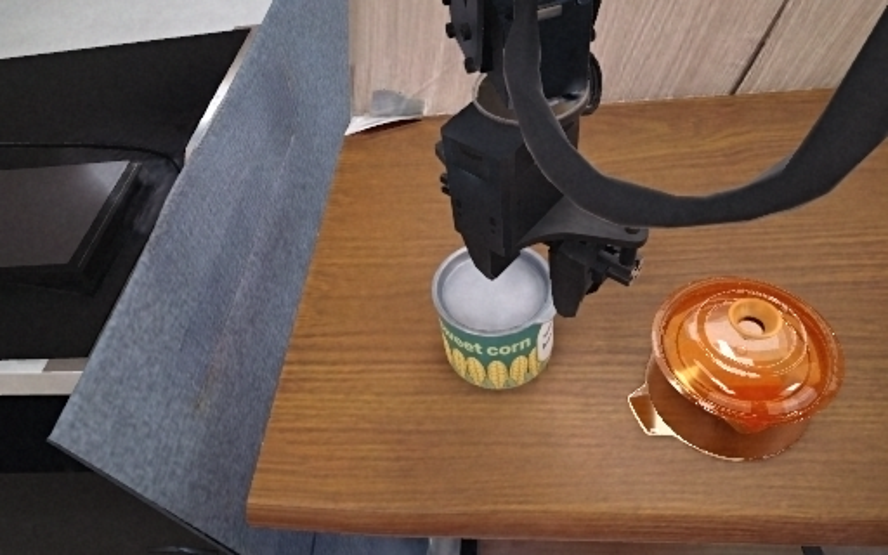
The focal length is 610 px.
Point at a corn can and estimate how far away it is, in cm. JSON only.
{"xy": [495, 366], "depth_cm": 33.4}
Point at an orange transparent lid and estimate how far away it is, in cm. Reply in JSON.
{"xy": [751, 339], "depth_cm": 28.4}
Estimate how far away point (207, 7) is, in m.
0.706
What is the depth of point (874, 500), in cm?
29.0
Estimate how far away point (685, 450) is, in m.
0.317
